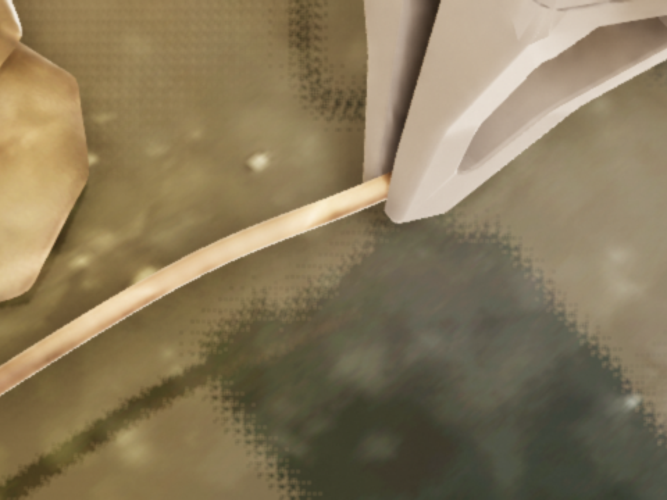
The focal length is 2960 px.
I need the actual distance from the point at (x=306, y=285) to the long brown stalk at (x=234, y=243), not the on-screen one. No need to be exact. Roughly 0.03 m.
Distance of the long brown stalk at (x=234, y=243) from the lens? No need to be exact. The depth is 0.52 m.
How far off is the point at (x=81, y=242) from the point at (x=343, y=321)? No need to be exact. Just about 0.05 m.
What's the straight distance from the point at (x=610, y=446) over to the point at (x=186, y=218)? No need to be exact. Around 0.09 m, point to point.
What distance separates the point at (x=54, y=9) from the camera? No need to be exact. 0.57 m.
